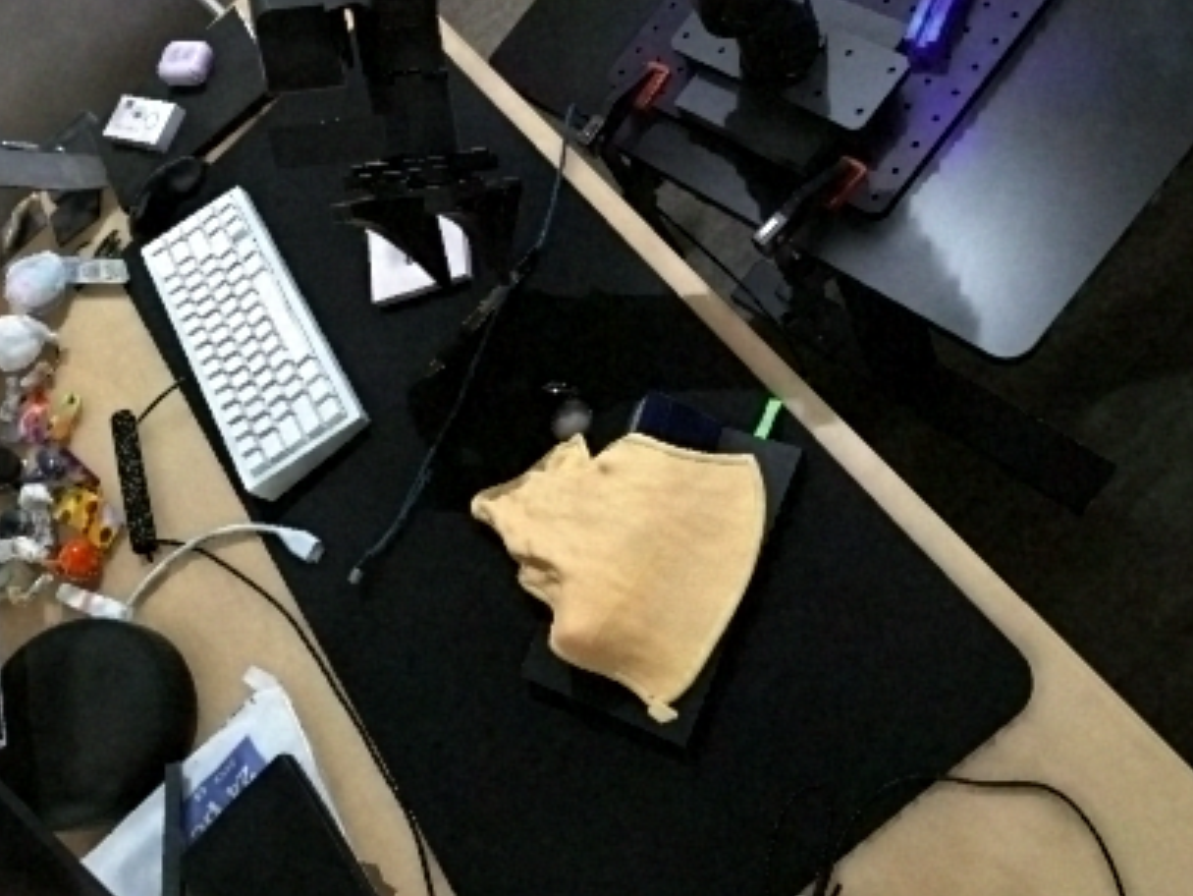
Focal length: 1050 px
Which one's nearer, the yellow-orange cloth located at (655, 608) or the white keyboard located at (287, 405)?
yellow-orange cloth
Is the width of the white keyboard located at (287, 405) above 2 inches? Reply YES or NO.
YES
